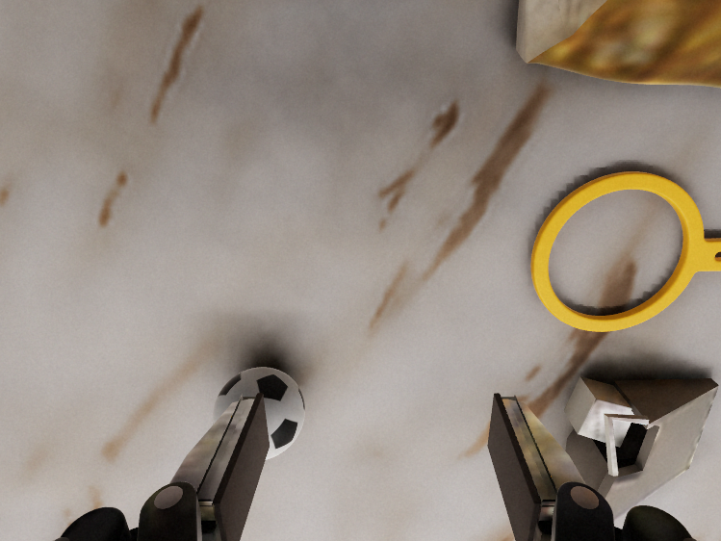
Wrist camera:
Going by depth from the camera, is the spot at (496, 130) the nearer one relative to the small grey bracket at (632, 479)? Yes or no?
yes

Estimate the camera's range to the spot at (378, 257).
0.16 meters

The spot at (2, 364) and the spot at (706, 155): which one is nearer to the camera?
the spot at (706, 155)

